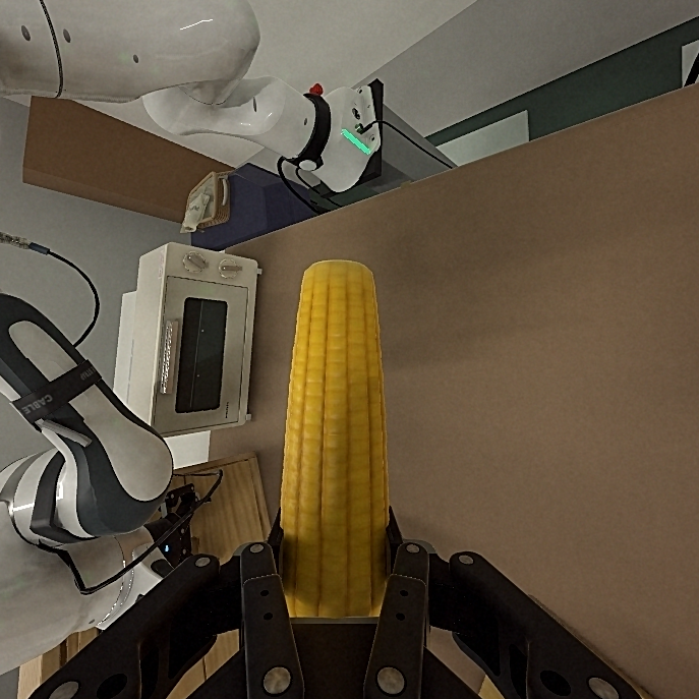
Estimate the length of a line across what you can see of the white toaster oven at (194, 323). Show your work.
True span ≈ 35.8 cm
Endpoints: (186, 434), (200, 248)
Apparent span = √((200 − 186)² + (434 − 248)²) = 187 px
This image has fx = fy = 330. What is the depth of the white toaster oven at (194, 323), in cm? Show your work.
Depth = focal length × true span / apparent span = 330 × 35.8 / 187 = 63.2 cm
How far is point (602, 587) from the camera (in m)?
0.284
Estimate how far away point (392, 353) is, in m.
0.464
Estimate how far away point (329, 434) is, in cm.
13.8
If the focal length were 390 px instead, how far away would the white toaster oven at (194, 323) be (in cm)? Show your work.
Depth = focal length × true span / apparent span = 390 × 35.8 / 187 = 74.7 cm
